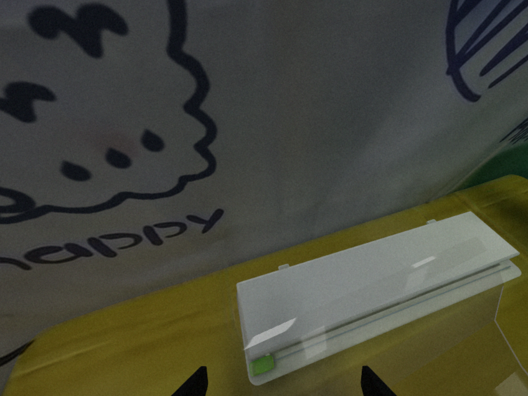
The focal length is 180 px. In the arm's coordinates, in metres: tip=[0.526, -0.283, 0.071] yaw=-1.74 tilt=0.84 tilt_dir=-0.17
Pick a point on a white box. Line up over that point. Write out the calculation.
White box: pixel (276, 302)
Where the gripper would land: (284, 367)
Error right in the image ≈ -0.009 m
Error up in the image ≈ 0.053 m
Image right, in the arm's axes = (cos(yaw), sin(yaw)) = (cos(-1.74), sin(-1.74)) = (-0.168, -0.986)
Image up, in the arm's axes = (-sin(yaw), cos(yaw)) = (0.986, -0.168)
Move = error right * image right + error up * image up = -0.009 * (-0.168, -0.986) + 0.053 * (0.986, -0.168) = (0.054, 0.000) m
Goal = tip + move = (0.526, -0.283) + (0.054, 0.000) = (0.580, -0.283) m
Distance to move = sqrt(0.054^2 + 0.000^2) = 0.054 m
Lined up before the move (within 0.02 m)? 0.054 >= 0.02, so no
